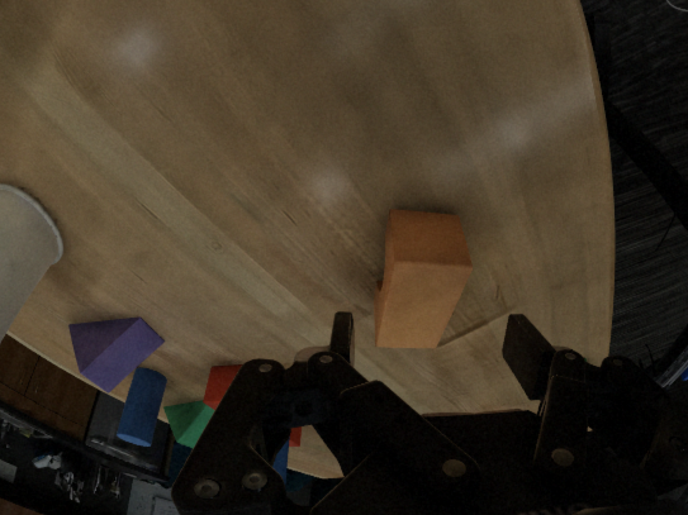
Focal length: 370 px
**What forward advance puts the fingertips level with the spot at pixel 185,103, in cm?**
0.8 cm

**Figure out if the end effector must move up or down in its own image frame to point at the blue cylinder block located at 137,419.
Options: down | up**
down

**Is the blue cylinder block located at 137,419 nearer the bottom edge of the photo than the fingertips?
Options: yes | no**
yes

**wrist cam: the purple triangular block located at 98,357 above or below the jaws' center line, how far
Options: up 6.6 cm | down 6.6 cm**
down 6.6 cm

